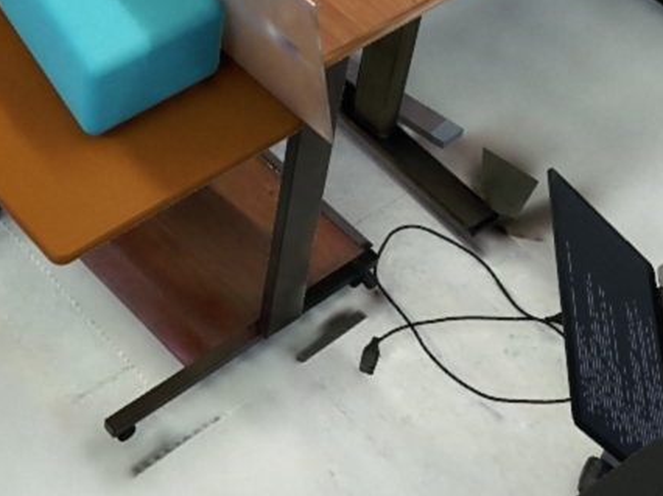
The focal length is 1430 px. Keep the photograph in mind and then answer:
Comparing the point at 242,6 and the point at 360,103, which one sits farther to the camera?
the point at 360,103

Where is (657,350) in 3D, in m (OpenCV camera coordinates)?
(0.384, 0.119, 1.742)

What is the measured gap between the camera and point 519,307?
2540 mm

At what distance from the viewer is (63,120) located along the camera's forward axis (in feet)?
6.10

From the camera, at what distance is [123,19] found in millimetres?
1794

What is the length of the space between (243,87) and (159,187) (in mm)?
215

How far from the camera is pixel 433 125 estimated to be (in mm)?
2769

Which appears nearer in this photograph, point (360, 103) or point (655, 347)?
point (655, 347)

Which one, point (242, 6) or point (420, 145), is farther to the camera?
point (420, 145)

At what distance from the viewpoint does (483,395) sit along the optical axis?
95.26 inches

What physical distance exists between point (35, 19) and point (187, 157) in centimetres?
27.1

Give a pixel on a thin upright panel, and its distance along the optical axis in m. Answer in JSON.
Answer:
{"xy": [293, 66], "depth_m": 1.809}

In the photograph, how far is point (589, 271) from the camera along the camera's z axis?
65.74 inches

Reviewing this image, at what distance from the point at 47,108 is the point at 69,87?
6.7 cm

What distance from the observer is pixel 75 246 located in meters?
1.74

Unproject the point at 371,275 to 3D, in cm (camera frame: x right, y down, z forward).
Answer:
(6.8, 4.8, 251.6)

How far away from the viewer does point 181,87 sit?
1.90 metres

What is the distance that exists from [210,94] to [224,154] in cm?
11.0
